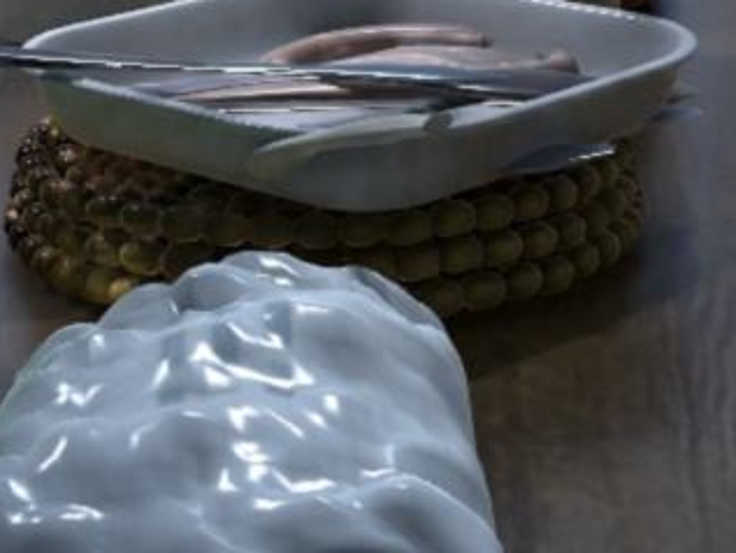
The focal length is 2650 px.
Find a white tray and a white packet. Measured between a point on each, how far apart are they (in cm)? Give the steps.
White tray: pixel (530, 96), depth ≈ 66.9 cm
White packet: pixel (124, 498), depth ≈ 48.2 cm
Offset in the image plane ≈ 11.9 cm
Depth offset = 66.9 - 48.2 = 18.7 cm
Total distance = √(offset in the image plane² + depth offset²) = √(11.9² + 18.7²) = 22.2 cm
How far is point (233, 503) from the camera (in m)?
0.477
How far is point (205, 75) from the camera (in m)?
0.739
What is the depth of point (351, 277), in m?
0.560
